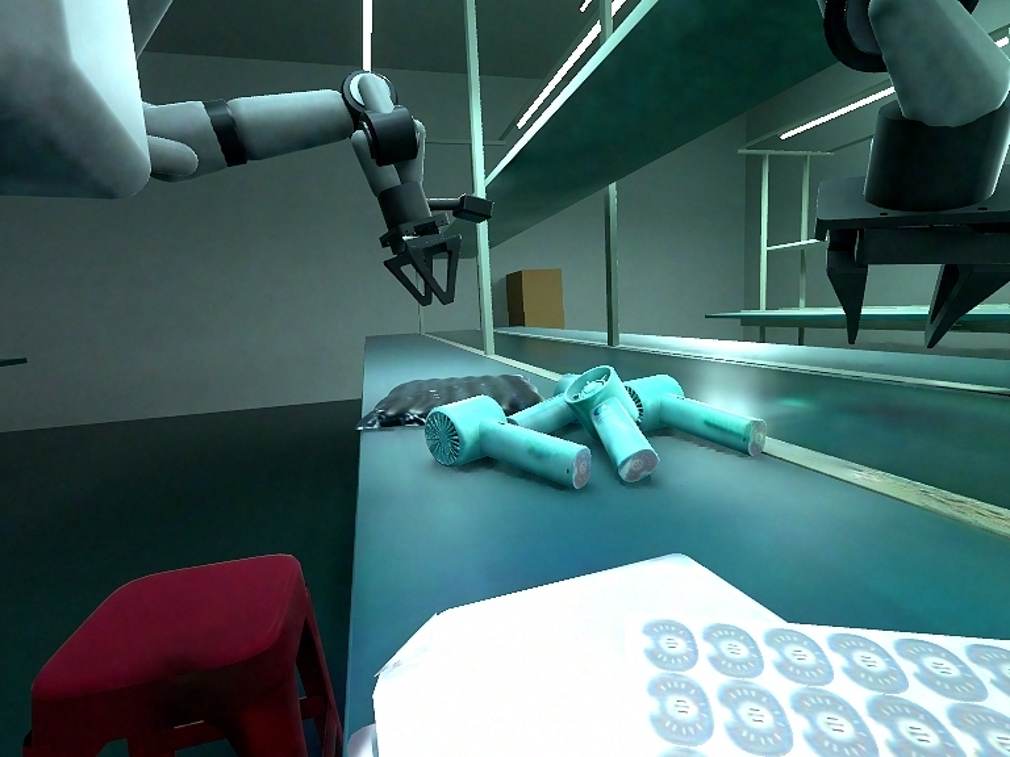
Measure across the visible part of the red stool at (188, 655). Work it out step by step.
Physical size ≈ 39.2 cm
Edges: (52, 655), (323, 655)
Size in the image = 323 − 52 = 271 px
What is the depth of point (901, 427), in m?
0.474
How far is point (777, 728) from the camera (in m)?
0.147
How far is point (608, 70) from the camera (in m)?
0.711
